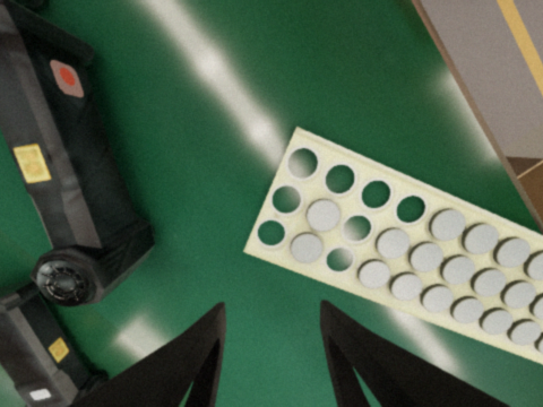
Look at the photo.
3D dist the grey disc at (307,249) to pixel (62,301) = 158 mm.
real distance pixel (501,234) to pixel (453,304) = 72 mm.
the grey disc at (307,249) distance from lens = 189 mm.
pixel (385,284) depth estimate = 199 mm.
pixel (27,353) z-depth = 203 mm.
